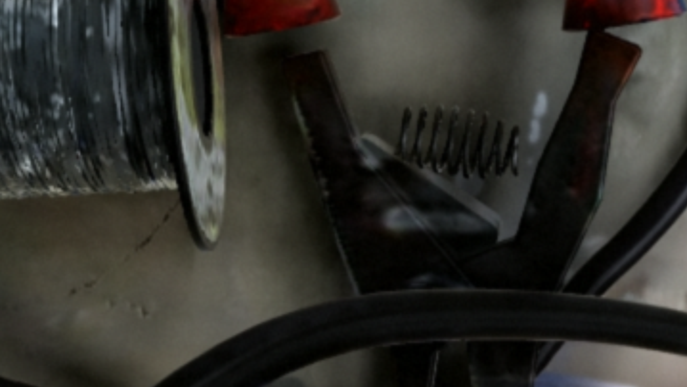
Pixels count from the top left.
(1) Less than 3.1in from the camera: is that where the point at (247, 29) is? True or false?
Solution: false
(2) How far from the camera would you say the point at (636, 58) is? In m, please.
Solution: 0.142m from the camera.
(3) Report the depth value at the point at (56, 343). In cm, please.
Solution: Somewhere near 17.7cm.
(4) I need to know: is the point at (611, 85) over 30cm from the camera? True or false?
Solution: false
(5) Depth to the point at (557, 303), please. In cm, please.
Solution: 14.5cm or so.
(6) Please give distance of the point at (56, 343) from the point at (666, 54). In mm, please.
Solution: roughly 119mm
